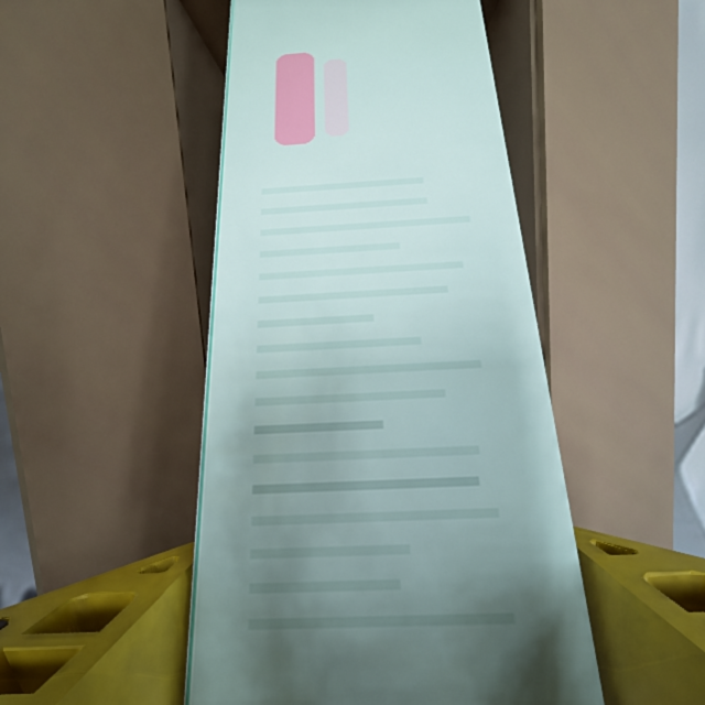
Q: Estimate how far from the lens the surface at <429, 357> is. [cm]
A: 8.2 centimeters
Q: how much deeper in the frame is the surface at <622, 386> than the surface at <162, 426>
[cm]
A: 2.4 centimeters
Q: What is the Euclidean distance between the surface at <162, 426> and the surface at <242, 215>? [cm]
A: 6.2 centimeters
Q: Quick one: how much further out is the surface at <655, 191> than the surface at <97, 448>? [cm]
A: 4.0 centimeters
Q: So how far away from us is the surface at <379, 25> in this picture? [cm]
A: 10.9 centimeters
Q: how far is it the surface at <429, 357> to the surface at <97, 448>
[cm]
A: 7.9 centimeters
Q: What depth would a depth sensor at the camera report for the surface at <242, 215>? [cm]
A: 9.4 centimeters
